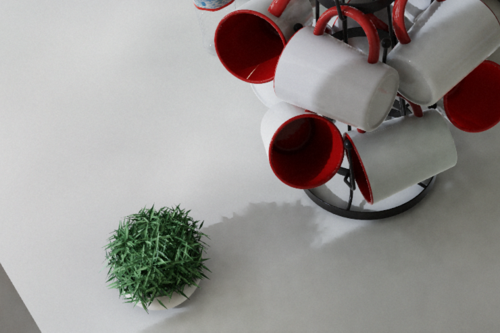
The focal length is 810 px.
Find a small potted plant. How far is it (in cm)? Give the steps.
Pixel: (141, 265)
Edges: (131, 214), (180, 303)
Span in the image = √((180 - 131)² + (303 - 214)²) = 102 px
Actual span ≈ 12.0 cm
Depth = focal length · actual span / span in the image = 810 · 12.0 / 102 = 95.3 cm
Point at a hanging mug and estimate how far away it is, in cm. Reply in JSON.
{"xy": [309, 135], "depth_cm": 102.7}
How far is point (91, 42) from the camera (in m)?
1.360
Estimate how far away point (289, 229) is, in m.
1.039
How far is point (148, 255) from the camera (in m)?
0.907
